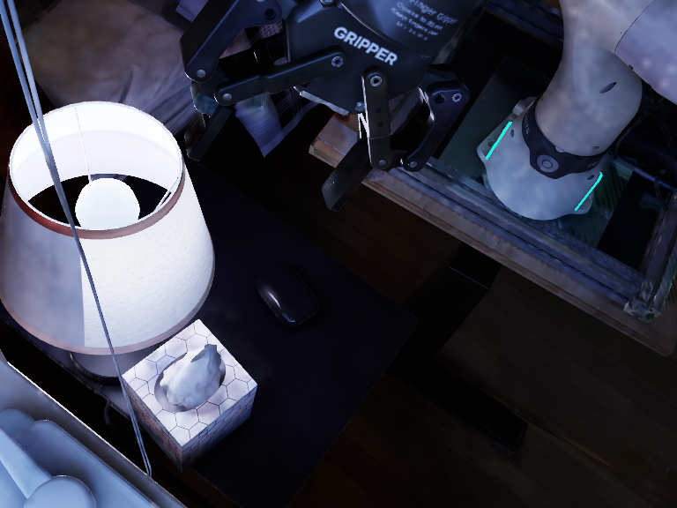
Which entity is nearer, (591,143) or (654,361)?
(591,143)

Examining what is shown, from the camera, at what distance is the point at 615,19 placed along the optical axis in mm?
820

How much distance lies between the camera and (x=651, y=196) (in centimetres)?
122.6

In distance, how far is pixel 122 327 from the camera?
0.743 metres

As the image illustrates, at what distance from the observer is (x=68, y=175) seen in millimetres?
849

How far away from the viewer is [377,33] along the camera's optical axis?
0.354 m

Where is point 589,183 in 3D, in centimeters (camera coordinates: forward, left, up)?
(105.7, -34.9, 9.7)

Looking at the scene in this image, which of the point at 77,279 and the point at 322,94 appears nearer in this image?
the point at 322,94

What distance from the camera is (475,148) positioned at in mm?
1156

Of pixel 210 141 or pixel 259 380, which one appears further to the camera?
pixel 259 380

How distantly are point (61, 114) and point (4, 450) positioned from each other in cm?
58.4

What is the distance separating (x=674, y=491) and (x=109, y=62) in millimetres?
1544

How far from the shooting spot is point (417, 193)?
3.796ft

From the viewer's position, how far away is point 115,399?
3.250 ft

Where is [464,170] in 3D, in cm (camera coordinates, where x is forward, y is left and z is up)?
(113.3, -18.7, 12.4)

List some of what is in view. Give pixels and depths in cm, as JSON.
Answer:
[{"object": "lamp cord", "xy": [113, 430], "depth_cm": 97.7}, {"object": "long thin cord", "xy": [53, 171], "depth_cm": 26.8}, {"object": "patterned tissue box", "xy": [219, 411], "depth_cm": 87.6}]

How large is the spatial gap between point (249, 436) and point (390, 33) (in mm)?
746

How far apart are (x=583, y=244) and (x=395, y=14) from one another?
83.5 cm
